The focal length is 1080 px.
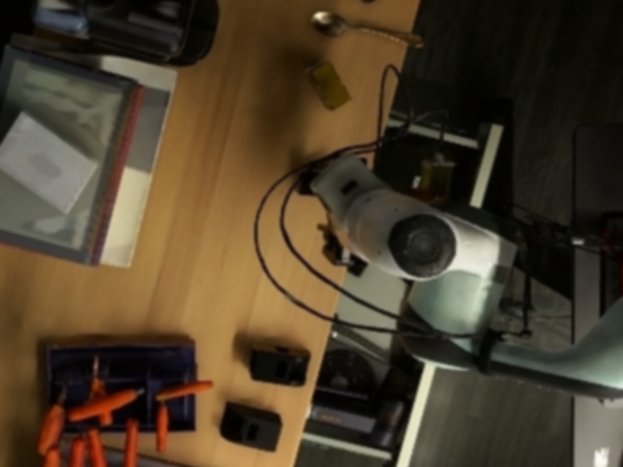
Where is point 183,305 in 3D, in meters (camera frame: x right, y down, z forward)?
(-0.184, 0.103, 1.553)

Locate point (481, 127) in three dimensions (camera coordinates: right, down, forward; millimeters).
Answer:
(263, -166, 1715)

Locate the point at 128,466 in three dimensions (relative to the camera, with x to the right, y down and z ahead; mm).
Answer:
(-239, 304, 1419)

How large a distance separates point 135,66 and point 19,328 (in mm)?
414

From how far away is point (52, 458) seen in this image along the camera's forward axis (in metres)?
1.318

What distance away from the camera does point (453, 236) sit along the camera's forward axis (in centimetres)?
115.2

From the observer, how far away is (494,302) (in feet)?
4.009

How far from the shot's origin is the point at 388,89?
1542mm

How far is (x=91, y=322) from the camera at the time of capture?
1541mm

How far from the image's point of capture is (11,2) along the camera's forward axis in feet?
7.719

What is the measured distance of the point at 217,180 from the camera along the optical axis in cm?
153.2

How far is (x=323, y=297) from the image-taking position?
157.7cm

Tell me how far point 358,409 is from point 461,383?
3.094 feet

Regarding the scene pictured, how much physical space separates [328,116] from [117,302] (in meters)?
0.401

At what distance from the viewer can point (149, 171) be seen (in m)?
1.458
